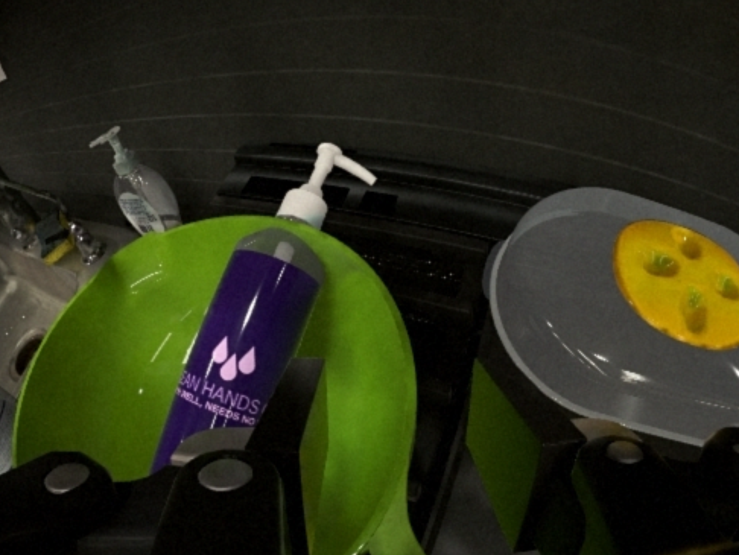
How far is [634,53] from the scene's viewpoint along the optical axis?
0.214 m

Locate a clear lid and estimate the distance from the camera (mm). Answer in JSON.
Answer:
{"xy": [698, 309], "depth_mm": 181}

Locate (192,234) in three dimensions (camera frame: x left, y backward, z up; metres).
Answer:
(0.092, -0.201, 0.023)

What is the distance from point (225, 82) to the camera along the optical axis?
358 millimetres

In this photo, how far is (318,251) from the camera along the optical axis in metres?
0.191

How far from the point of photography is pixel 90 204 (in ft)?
1.942

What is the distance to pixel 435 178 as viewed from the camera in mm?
321

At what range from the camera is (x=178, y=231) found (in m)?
0.197

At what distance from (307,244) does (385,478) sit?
11.1cm

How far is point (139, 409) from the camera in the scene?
20.5 centimetres

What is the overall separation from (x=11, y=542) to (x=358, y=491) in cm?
16.3

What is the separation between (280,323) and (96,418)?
5.04 inches

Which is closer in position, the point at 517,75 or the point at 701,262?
the point at 701,262

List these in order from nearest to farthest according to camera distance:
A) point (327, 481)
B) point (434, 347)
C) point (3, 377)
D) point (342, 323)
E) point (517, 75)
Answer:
point (327, 481) → point (342, 323) → point (517, 75) → point (434, 347) → point (3, 377)

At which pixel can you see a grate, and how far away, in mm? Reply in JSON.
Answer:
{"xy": [466, 257], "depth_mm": 293}

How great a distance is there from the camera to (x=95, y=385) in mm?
190

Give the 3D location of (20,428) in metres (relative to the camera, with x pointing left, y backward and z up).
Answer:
(0.162, -0.132, -0.066)

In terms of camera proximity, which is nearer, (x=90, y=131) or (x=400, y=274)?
(x=400, y=274)

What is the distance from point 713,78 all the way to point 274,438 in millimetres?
336
